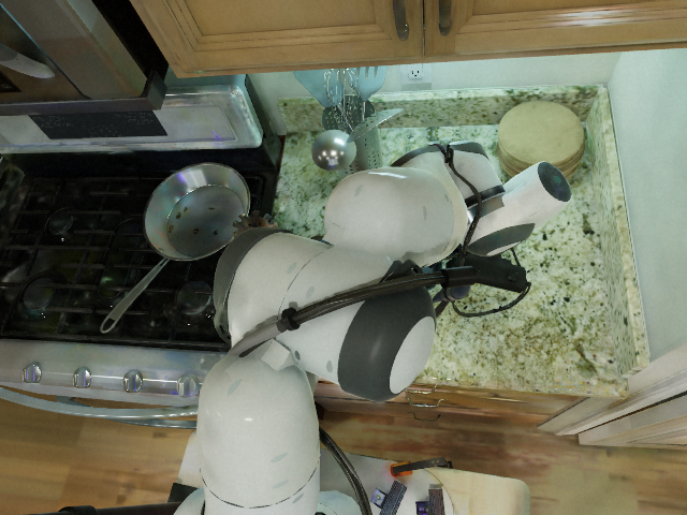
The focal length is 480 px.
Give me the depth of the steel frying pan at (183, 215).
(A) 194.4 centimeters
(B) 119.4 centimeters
B
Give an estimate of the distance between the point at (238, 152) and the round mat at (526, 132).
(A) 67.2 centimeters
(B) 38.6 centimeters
A
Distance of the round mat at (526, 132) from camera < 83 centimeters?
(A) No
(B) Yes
A
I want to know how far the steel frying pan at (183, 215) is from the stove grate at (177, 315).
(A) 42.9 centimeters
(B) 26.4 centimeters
B
